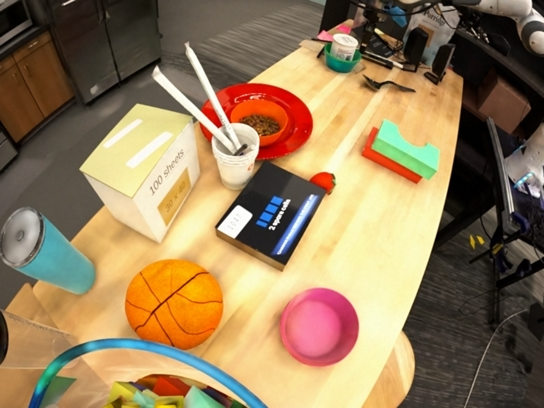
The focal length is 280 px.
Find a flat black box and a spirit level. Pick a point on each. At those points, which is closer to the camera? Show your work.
Flat black box: pixel (281, 226), depth: about 45.8 cm
Spirit level: pixel (372, 59), depth: about 84.3 cm
Compare the depths: 45.8 < 84.3
Closer: flat black box
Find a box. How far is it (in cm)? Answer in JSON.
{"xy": [133, 183], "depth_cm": 33.5}
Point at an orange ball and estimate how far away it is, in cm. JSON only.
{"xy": [186, 298], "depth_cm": 32.3}
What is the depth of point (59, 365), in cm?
13.7
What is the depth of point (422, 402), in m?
1.13
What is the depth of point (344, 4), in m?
1.62
